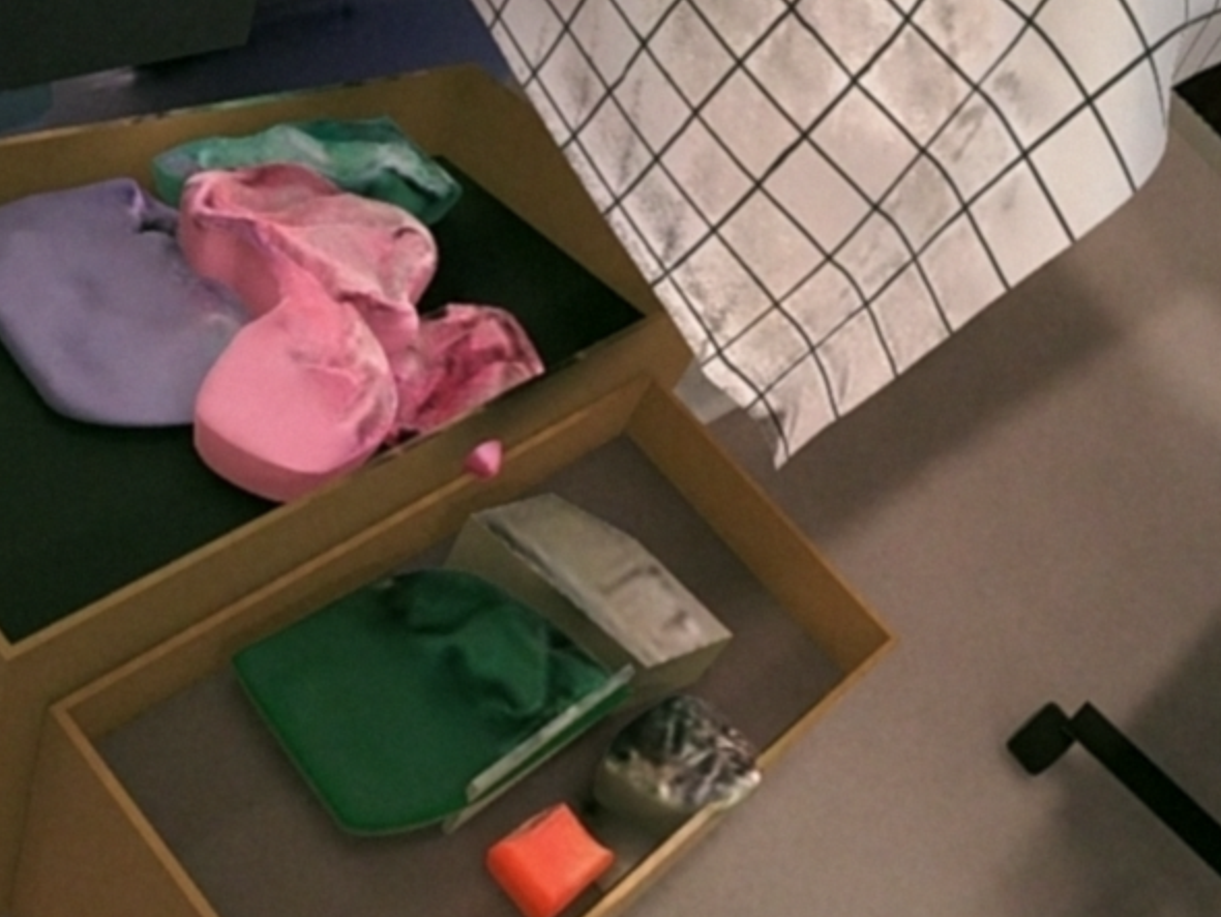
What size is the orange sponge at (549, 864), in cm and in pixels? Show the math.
Actual size ≈ 4.3 cm
Opposite edges: (517, 830), (577, 893)
Apparent size = √((577 - 517)² + (893 - 830)²) = 87 px
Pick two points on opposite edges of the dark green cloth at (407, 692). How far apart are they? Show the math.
Actual size ≈ 14.5 cm
Opposite edges: (298, 769), (533, 606)
Apparent size = √((533 - 298)² + (769 - 606)²) = 286 px
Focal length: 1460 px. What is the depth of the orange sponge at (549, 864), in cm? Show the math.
Depth = focal length × actual size / apparent size = 1460 × 4.3 / 87 = 72.2 cm
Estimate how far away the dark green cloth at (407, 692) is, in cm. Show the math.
Depth = focal length × actual size / apparent size = 1460 × 14.5 / 286 = 74.0 cm
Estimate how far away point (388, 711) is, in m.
0.71
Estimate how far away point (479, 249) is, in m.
0.95
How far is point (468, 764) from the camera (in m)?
0.71
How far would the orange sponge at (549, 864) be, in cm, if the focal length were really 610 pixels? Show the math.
Depth = focal length × actual size / apparent size = 610 × 4.3 / 87 = 30.1 cm
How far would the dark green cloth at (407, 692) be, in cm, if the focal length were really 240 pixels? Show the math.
Depth = focal length × actual size / apparent size = 240 × 14.5 / 286 = 12.2 cm
